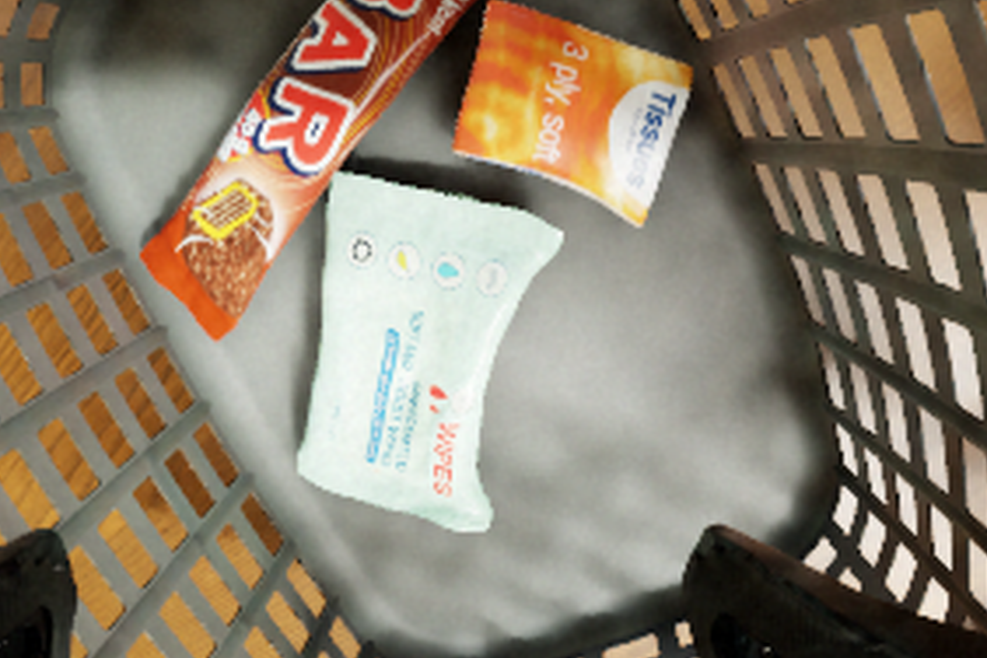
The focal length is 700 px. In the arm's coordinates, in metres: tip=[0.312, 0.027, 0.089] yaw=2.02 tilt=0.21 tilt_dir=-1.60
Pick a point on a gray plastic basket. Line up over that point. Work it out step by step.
Gray plastic basket: pixel (607, 512)
Going straight down, the gripper lands at: (470, 298)
Error right in the image ≈ 0.062 m
Error up in the image ≈ -0.099 m
Image right, in the arm's axes = (cos(yaw), sin(yaw)) = (cos(2.02), sin(2.02)) = (-0.434, 0.901)
Image up, in the arm's axes = (-sin(yaw), cos(yaw)) = (-0.901, -0.434)
Move = error right * image right + error up * image up = 0.062 * (-0.434, 0.901) + (-0.099) * (-0.901, -0.434) = (0.062, 0.099) m
Target = tip + move = (0.312, 0.027) + (0.062, 0.099) = (0.374, 0.126) m
Length of the move = sqrt(0.062^2 + 0.099^2) = 0.117 m
Lined up before moving (within 0.02 m)? 0.117 >= 0.02, so no
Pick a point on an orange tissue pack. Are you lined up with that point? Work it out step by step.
Orange tissue pack: pixel (516, 106)
Going straight down, the gripper lands at: (470, 298)
Error right in the image ≈ 0.012 m
Error up in the image ≈ 0.065 m
Image right, in the arm's axes = (cos(yaw), sin(yaw)) = (cos(2.02), sin(2.02)) = (-0.434, 0.901)
Image up, in the arm's axes = (-sin(yaw), cos(yaw)) = (-0.901, -0.434)
Move = error right * image right + error up * image up = 0.012 * (-0.434, 0.901) + 0.065 * (-0.901, -0.434) = (-0.064, -0.017) m
Target = tip + move = (0.312, 0.027) + (-0.064, -0.017) = (0.248, 0.010) m
Length of the move = sqrt((-0.064)^2 + (-0.017)^2) = 0.066 m
Lined up (within 0.02 m)? 0.066 >= 0.02, so no
